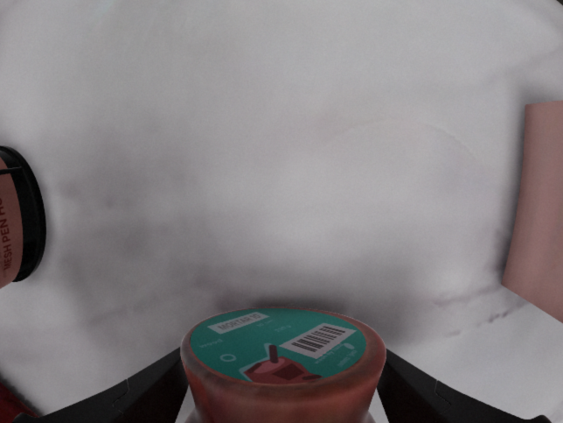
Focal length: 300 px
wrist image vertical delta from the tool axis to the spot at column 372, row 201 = up: 57 millimeters
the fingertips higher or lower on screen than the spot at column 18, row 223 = lower
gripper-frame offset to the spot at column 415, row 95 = right: 62 millimeters; up: 107 millimeters; forward: 43 millimeters
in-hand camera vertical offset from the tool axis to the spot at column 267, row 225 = up: 47 millimeters
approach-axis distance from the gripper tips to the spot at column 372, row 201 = 35 millimeters
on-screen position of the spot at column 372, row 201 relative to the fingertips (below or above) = above
